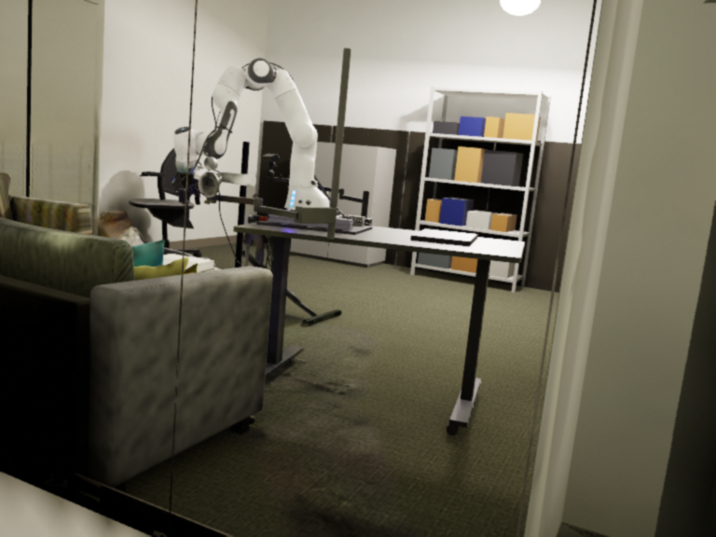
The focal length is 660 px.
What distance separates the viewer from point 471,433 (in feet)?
8.913

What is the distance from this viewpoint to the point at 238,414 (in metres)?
2.402

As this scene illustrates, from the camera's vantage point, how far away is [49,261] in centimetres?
202.1

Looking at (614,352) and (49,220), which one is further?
(49,220)

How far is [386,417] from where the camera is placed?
2.799 m

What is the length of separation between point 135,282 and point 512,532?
1350 mm

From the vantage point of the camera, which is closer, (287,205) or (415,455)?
(415,455)

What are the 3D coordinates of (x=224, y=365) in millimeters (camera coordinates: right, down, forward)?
(-462, 336, 2277)

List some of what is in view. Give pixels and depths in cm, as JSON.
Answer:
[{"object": "flat rectangular slab", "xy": [458, 239], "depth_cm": 275.9}]

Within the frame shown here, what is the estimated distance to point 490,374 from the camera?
3.531m

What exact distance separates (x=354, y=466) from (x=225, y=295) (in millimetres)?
754

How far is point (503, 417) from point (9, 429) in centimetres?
194.6

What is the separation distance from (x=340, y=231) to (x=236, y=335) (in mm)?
740

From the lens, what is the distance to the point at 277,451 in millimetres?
2380

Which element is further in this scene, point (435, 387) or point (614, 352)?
point (435, 387)

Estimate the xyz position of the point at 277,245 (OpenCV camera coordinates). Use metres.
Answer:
(-0.371, -0.105, 3.037)

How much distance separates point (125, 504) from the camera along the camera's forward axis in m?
1.832

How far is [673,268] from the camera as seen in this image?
1.864 m
